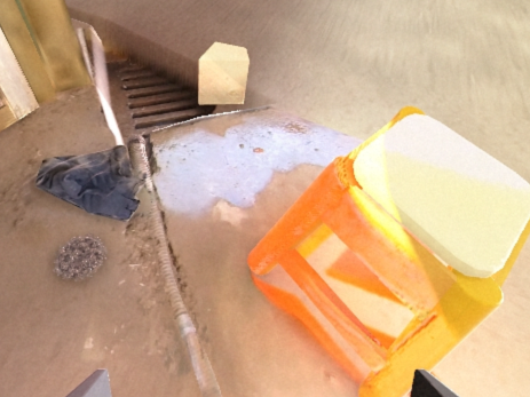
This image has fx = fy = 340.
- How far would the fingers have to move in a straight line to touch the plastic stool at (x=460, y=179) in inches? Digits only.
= 14.1
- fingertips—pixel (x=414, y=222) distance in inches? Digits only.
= 10.8
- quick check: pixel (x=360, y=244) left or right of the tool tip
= right
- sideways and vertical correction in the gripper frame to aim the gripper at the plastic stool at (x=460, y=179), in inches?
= 9.1 to the right, then 1.0 down
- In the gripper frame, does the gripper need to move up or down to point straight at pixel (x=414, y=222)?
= down
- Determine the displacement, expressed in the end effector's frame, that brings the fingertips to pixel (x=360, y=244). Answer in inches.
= 4.7 to the right, then 3.9 down, then 10.0 forward
